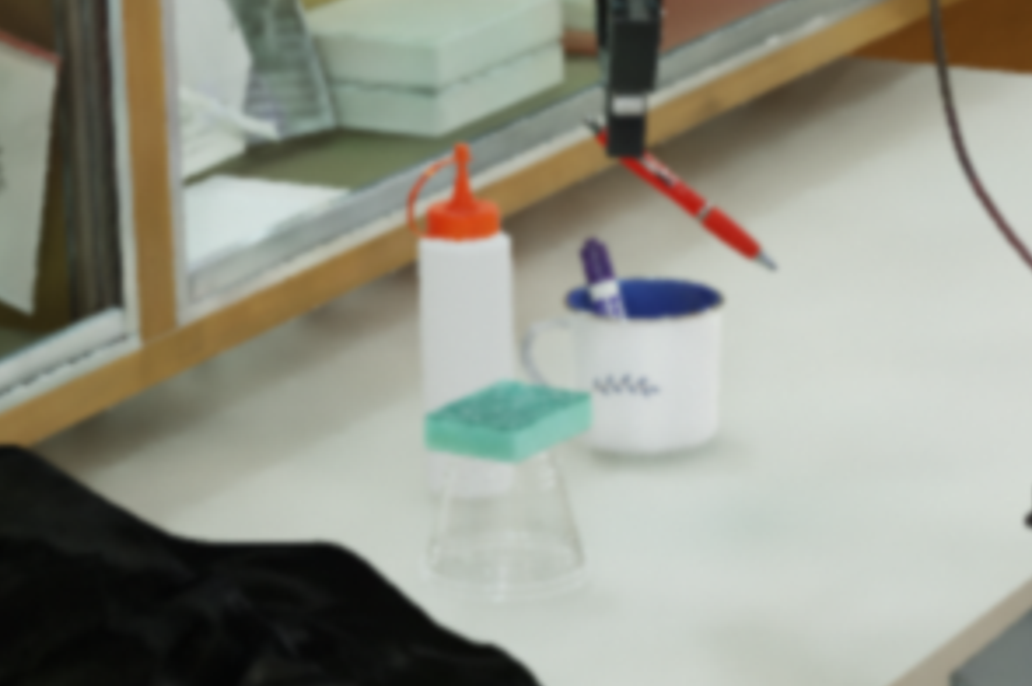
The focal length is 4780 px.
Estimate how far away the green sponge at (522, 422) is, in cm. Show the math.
Physical size ≈ 8.2 cm
Opposite edges: (434, 409), (580, 432)
Apparent size = √((580 - 434)² + (432 - 409)²) = 148 px
Depth = focal length × physical size / apparent size = 4780 × 8.2 / 148 = 264.8 cm
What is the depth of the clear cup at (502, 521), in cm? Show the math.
Physical size ≈ 7.7 cm
Opposite edges: (434, 527), (572, 516)
Apparent size = √((572 - 434)² + (527 - 516)²) = 138 px
Depth = focal length × physical size / apparent size = 4780 × 7.7 / 138 = 266.7 cm
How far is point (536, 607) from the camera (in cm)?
261.7
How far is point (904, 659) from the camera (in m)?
2.533
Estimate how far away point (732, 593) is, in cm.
263.8
